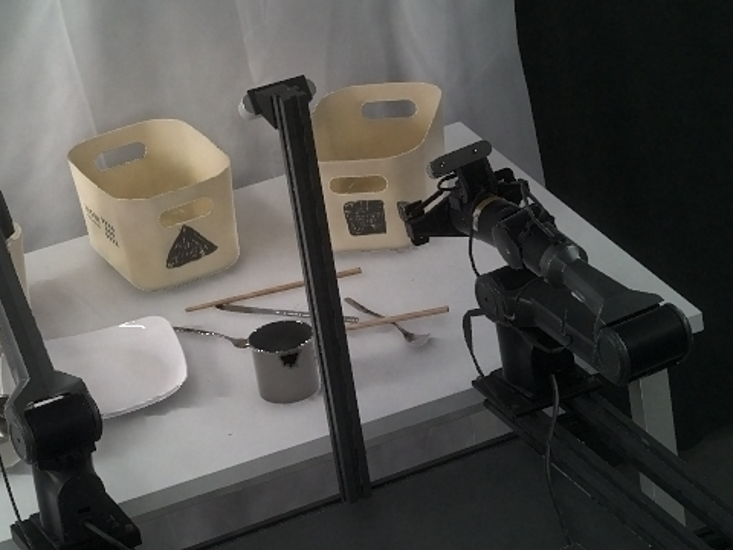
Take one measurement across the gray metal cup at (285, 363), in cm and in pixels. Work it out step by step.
True size ≈ 11.1 cm
Endpoints: (276, 320), (294, 403)
Size in the image = √((294 - 276)² + (403 - 320)²) = 85 px
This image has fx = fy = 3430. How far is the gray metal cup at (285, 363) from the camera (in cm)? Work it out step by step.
Depth = focal length · true size / size in the image = 3430 · 11.1 / 85 = 447.9 cm
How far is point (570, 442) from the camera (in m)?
4.04
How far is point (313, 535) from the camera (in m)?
3.99
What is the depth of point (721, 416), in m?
5.49
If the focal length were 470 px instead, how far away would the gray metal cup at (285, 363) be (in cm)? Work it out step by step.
Depth = focal length · true size / size in the image = 470 · 11.1 / 85 = 61.4 cm
